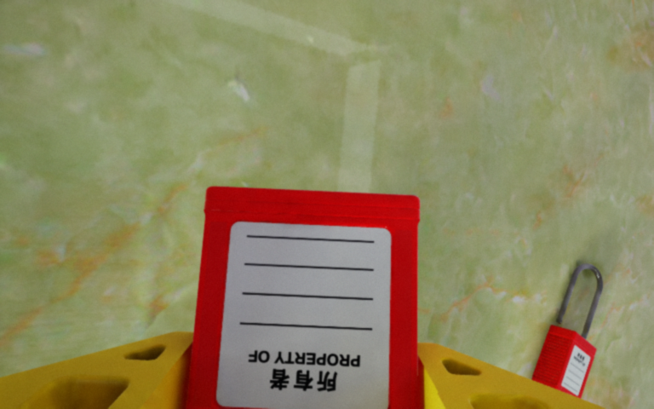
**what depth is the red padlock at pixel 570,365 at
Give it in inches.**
14.1 inches

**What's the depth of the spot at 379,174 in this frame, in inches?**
10.6 inches

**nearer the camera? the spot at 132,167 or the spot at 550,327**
the spot at 132,167

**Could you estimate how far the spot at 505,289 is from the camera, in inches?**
13.4 inches

